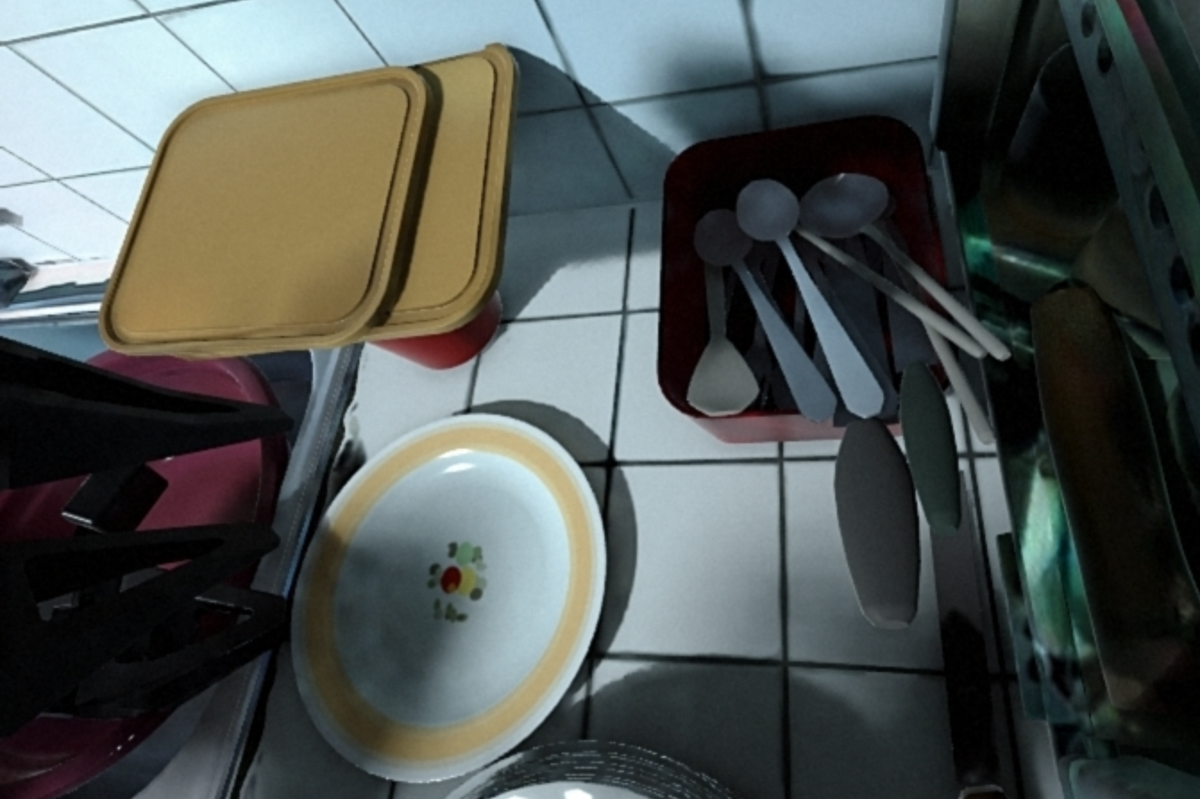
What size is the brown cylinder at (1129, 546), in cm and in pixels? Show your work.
Actual size ≈ 17.6 cm
Opposite edges: (1056, 291), (1177, 714)
Apparent size = √((1177 − 1056)² + (714 − 291)²) = 440 px
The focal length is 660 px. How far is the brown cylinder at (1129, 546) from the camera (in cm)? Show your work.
Depth = focal length × actual size ÷ apparent size = 660 × 17.6 ÷ 440 = 26.4 cm
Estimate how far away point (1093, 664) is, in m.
0.279
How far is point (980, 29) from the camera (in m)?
0.324
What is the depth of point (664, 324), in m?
0.378
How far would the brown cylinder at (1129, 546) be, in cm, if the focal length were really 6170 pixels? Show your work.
Depth = focal length × actual size ÷ apparent size = 6170 × 17.6 ÷ 440 = 246.8 cm
